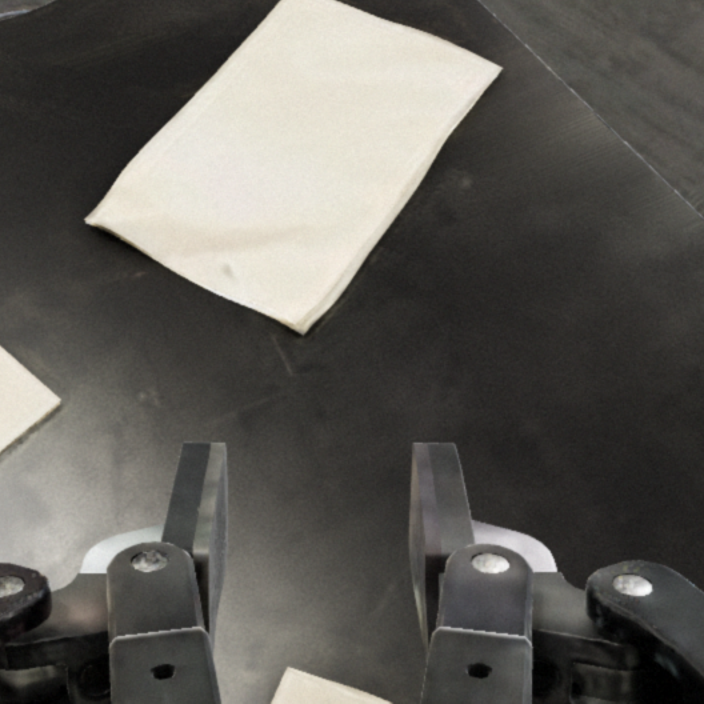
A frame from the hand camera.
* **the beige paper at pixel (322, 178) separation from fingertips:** 28.7 centimeters
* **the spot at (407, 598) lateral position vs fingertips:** Right: 2.9 centimeters
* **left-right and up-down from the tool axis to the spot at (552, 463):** Right: 8.2 centimeters; down: 8.7 centimeters
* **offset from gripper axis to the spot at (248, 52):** Left: 3.1 centimeters; up: 3.4 centimeters
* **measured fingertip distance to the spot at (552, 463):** 21.9 centimeters
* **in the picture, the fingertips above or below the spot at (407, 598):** Above
